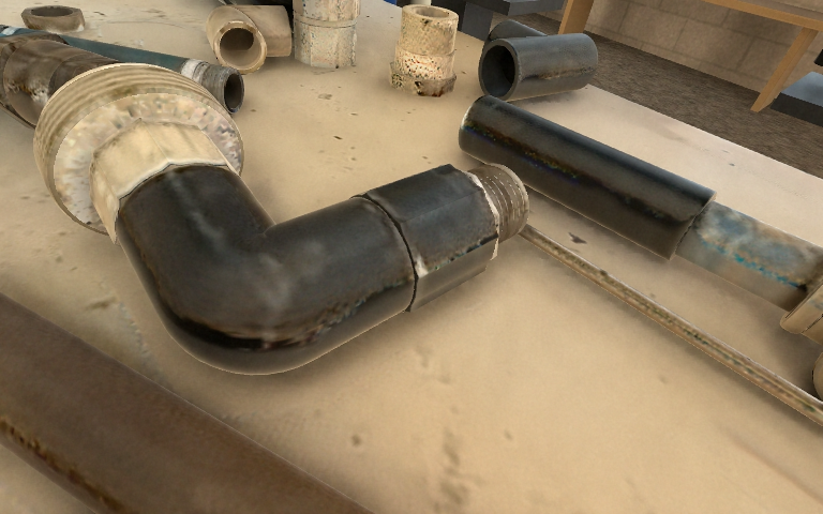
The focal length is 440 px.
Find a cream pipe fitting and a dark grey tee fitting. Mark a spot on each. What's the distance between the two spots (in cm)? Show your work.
Cream pipe fitting: pixel (414, 55), depth ≈ 24.3 cm
Dark grey tee fitting: pixel (530, 57), depth ≈ 24.0 cm
Gap across the image ≈ 6.4 cm
Depth gap = 24.3 − 24.0 = 0.3 cm
Straight-line distance = √(gap across the image² + depth gap²) = √(6.4² + 0.3²) = 6.4 cm
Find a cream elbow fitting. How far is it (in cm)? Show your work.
Pixel: (232, 43)
Opposite edges: (209, 40), (291, 40)
Span in the image = 291 − 209 = 82 px
Actual span ≈ 4.7 cm
Depth = focal length × actual span ÷ span in the image = 440 × 4.7 ÷ 82 = 25.2 cm
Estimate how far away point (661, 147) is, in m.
0.240
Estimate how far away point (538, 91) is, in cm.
25.7
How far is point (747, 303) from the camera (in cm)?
15.1
